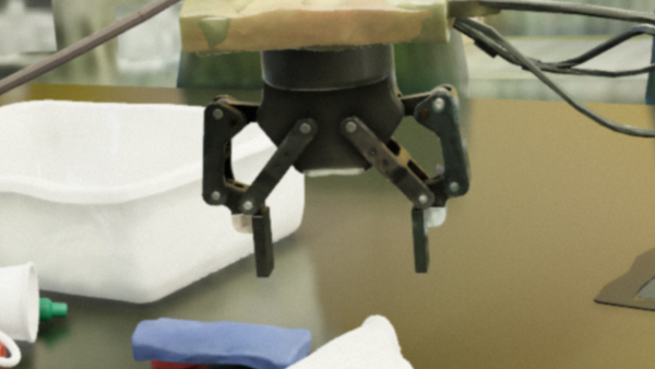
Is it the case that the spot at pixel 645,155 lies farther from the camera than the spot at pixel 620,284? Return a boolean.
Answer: true
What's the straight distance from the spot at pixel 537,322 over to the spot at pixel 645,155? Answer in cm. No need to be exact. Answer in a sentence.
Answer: They're about 50 centimetres apart.
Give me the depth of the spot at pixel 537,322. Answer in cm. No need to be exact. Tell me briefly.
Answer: 110 centimetres from the camera.
